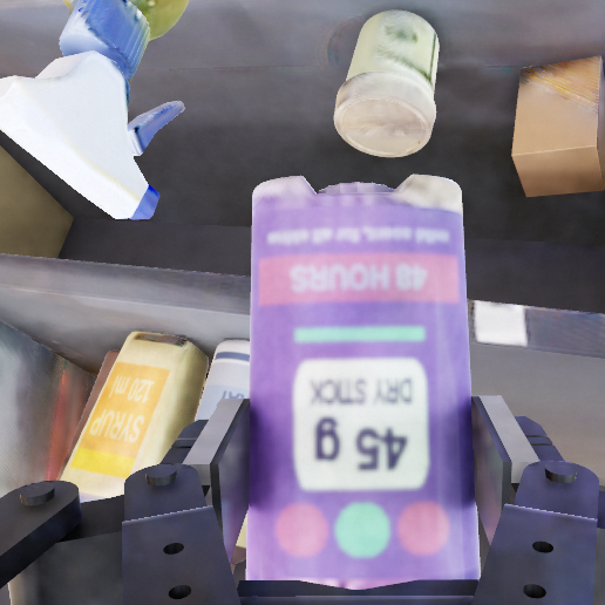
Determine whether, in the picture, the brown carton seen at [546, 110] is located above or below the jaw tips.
above
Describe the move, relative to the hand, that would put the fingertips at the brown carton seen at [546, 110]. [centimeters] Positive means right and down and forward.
(9.7, -8.9, 22.7)
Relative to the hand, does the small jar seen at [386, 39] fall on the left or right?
right
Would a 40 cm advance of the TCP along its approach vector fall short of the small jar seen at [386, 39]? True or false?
false
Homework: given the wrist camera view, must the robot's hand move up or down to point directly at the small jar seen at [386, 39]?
up
